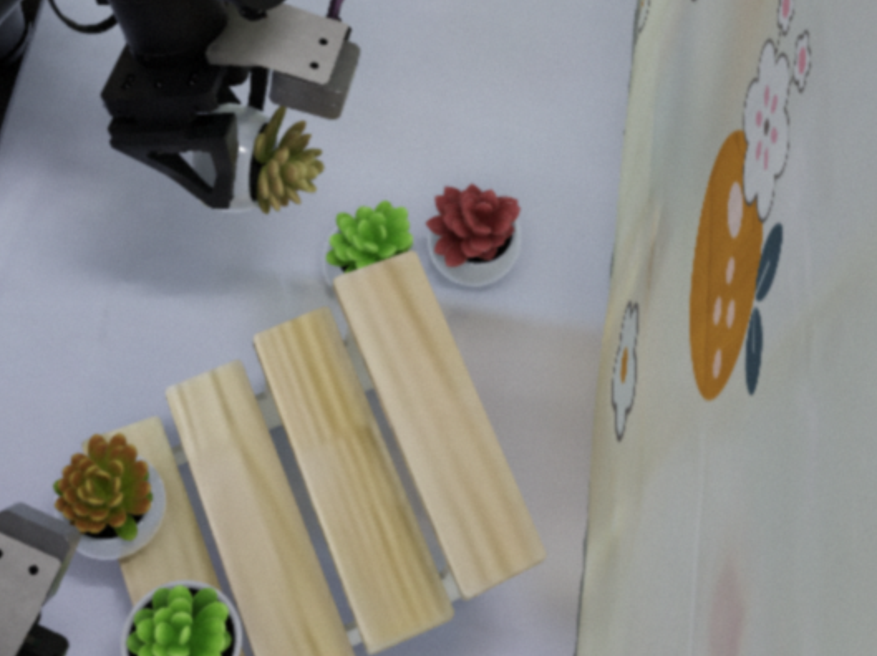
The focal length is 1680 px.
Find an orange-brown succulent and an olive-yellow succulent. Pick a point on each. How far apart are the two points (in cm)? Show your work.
Orange-brown succulent: pixel (87, 501), depth ~ 95.6 cm
Olive-yellow succulent: pixel (289, 163), depth ~ 97.8 cm
Difference in the image plane ~ 22.1 cm
Depth difference = 97.8 - 95.6 = 2.2 cm
Straight-line distance = sqrt(difference in the image plane**2 + depth difference**2) = sqrt(22.1**2 + 2.2**2) = 22.2 cm
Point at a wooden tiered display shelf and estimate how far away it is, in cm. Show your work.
Location: (446, 416)
Edge pixels: (235, 359), (357, 643)
Span in pixels = sqrt((357 - 235)**2 + (643 - 359)**2) = 309 px
Real span ~ 18.5 cm
Depth = focal length * real span / span in pixels = 1680 * 18.5 / 309 = 100.6 cm
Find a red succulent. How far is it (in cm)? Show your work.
Location: (481, 236)
Edge pixels: (473, 183), (473, 286)
Span in pixels = 286 - 183 = 103 px
Real span ~ 7.0 cm
Depth = focal length * real span / span in pixels = 1680 * 7.0 / 103 = 114.2 cm
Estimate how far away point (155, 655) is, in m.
0.92
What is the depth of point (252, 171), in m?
0.99
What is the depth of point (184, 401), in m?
1.01
